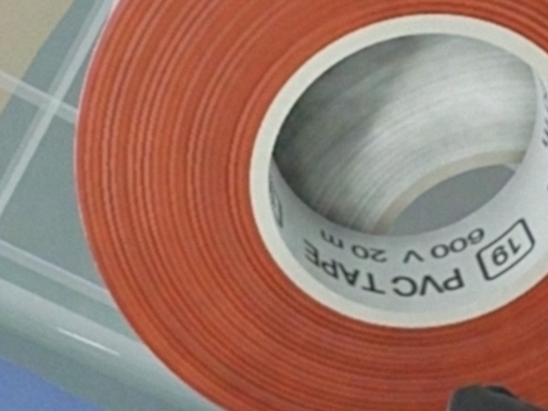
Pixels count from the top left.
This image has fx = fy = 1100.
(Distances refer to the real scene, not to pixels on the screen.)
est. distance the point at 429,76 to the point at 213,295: 3.6cm
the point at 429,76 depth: 13.0cm
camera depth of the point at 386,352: 12.5cm
